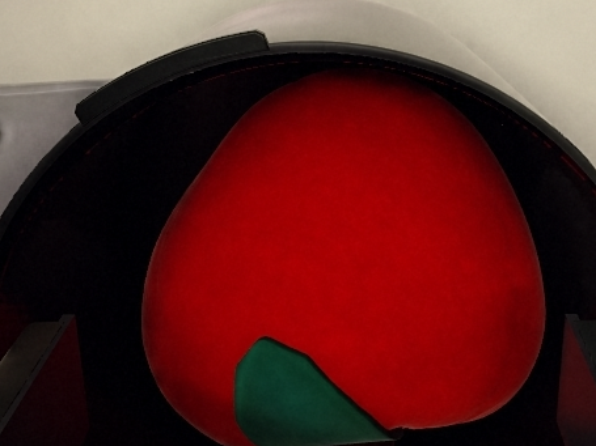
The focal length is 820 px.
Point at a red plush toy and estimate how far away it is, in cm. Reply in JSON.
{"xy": [300, 305], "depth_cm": 13.7}
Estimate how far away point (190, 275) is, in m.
0.149
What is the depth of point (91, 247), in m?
0.180
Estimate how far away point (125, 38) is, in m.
0.216
